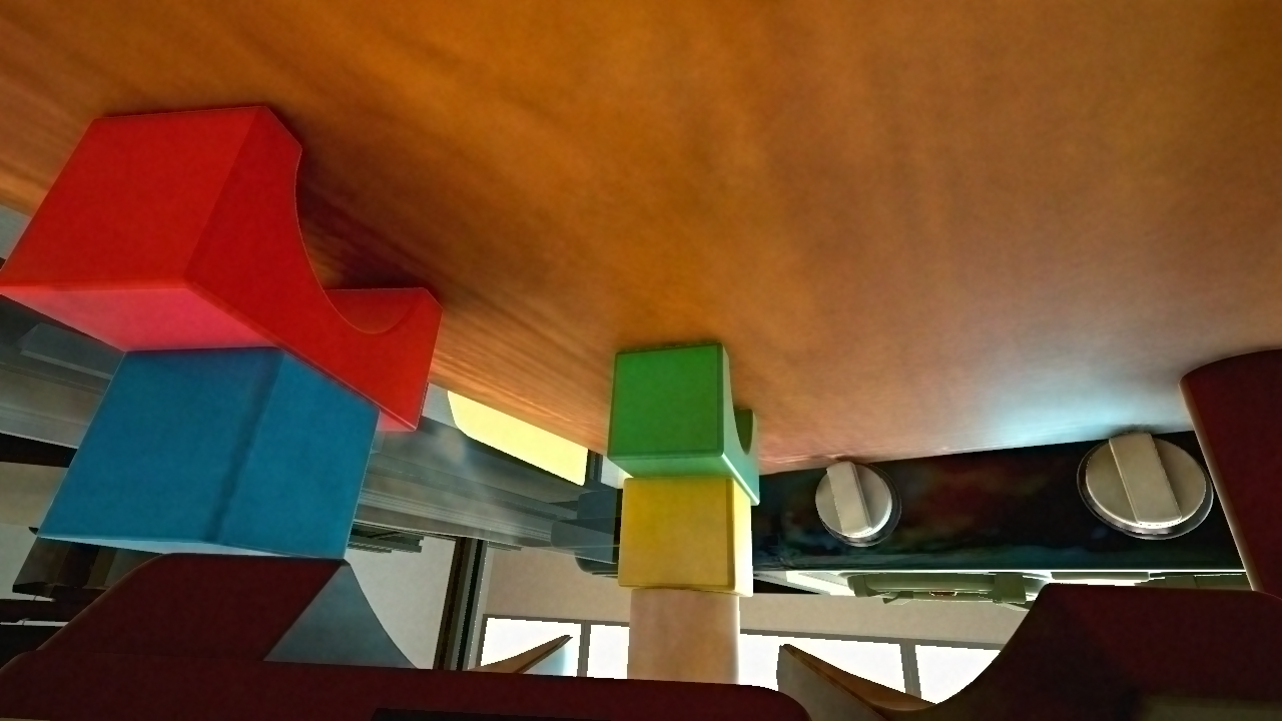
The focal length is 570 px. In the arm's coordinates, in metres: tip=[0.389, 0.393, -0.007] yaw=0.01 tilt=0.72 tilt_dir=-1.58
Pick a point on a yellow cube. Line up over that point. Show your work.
Yellow cube: pixel (683, 522)
Going straight down, the gripper lands at: (677, 592)
Gap right in the image ≈ 0.001 m
Gap up in the image ≈ 0.016 m
Image right, in the arm's axes = (cos(yaw), sin(yaw)) = (cos(0.01), sin(0.01)) = (1.000, 0.010)
Image up, in the arm's axes = (-sin(yaw), cos(yaw)) = (-0.010, 1.000)
Move = gap right × image right + gap up × image up = 0.001 × (1.000, 0.010) + 0.016 × (-0.010, 1.000) = (0.001, 0.016) m
New position = tip + move = (0.389, 0.393) + (0.001, 0.016) = (0.390, 0.409) m
Distance to move = √(0.001² + 0.016²) = 0.016 m
Already lined up (within 0.02 m)? 0.016 < 0.02, so yes
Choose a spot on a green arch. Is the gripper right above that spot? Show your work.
Green arch: pixel (692, 410)
Going straight down, the gripper lands at: (677, 592)
Gap right in the image ≈ 0.002 m
Gap up in the image ≈ 0.034 m
Image right, in the arm's axes = (cos(yaw), sin(yaw)) = (cos(0.01), sin(0.01)) = (1.000, 0.010)
Image up, in the arm's axes = (-sin(yaw), cos(yaw)) = (-0.010, 1.000)
Move = gap right × image right + gap up × image up = 0.002 × (1.000, 0.010) + 0.034 × (-0.010, 1.000) = (0.002, 0.034) m
New position = tip + move = (0.389, 0.393) + (0.002, 0.034) = (0.391, 0.427) m
Distance to move = √(0.002² + 0.034²) = 0.034 m
Lined up (within 0.02 m)? 0.034 ≥ 0.02, so no
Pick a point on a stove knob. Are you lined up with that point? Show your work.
Stove knob: pixel (856, 489)
Going straight down, the gripper lands at: (677, 592)
Gap right in the image ≈ 0.070 m
Gap up in the image ≈ -0.065 m, ignoring height (the point only appears above the landing spot because of the viewpoint)
Image right, in the arm's axes = (cos(yaw), sin(yaw)) = (cos(0.01), sin(0.01)) = (1.000, 0.010)
Image up, in the arm's axes = (-sin(yaw), cos(yaw)) = (-0.010, 1.000)
Move = gap right × image right + gap up × image up = 0.070 × (1.000, 0.010) + (-0.065) × (-0.010, 1.000) = (0.071, -0.064) m
New position = tip + move = (0.389, 0.393) + (0.071, -0.064) = (0.460, 0.329) m
Distance to move = √(0.071² + (-0.064)²) = 0.096 m
Lined up (within 0.02 m)? 0.096 ≥ 0.02, so no
